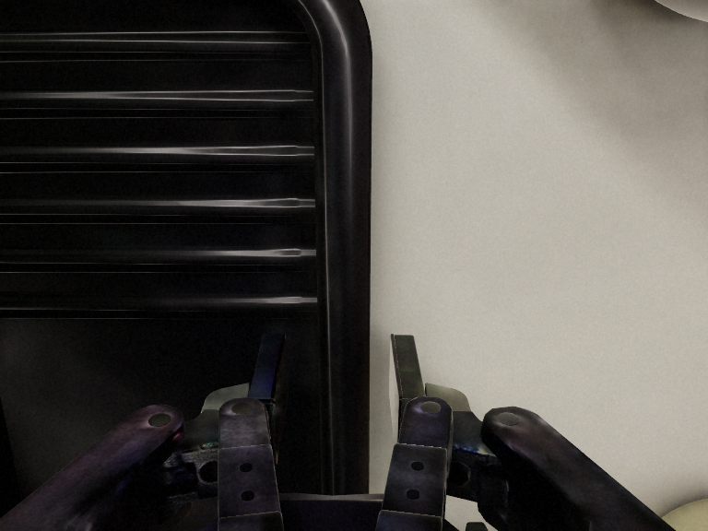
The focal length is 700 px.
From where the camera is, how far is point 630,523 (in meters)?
0.13

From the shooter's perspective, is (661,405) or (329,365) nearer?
(329,365)

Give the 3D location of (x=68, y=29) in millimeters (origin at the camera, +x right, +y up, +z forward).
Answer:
(-86, 71, 211)

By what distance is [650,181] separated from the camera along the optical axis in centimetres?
22.9

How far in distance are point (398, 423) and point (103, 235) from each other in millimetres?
121

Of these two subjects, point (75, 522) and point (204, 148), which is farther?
point (204, 148)

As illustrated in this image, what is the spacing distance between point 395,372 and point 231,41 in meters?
0.11

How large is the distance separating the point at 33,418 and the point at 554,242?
0.658ft

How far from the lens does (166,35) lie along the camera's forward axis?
0.21m

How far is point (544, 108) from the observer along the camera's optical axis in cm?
22.0

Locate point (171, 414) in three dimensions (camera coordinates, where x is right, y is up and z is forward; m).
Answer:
(-0.044, -0.036, 0.167)

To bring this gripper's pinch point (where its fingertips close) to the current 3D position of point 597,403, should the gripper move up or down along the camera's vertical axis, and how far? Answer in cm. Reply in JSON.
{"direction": "down", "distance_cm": 2.1}

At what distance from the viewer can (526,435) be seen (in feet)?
0.53

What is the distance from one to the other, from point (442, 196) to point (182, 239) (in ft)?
0.29

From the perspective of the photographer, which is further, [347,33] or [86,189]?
[86,189]

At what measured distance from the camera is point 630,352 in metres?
0.25

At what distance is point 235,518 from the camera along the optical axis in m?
0.13

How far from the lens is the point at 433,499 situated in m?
0.13

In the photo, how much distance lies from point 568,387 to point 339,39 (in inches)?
5.98

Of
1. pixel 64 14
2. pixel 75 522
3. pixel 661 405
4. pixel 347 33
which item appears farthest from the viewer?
pixel 661 405

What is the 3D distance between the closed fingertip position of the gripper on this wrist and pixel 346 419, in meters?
0.02

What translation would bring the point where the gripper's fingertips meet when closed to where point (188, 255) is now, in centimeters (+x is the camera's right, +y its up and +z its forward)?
(-5.1, 3.3, 1.8)

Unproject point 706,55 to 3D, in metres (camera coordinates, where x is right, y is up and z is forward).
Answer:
(0.108, 0.064, 0.214)

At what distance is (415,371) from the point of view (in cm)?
19.2

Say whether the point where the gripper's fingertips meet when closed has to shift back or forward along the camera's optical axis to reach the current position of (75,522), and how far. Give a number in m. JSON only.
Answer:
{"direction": "back", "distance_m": 0.082}

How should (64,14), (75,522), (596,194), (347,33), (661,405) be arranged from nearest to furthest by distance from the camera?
1. (75,522)
2. (347,33)
3. (64,14)
4. (596,194)
5. (661,405)

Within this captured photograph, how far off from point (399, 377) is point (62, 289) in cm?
12.8
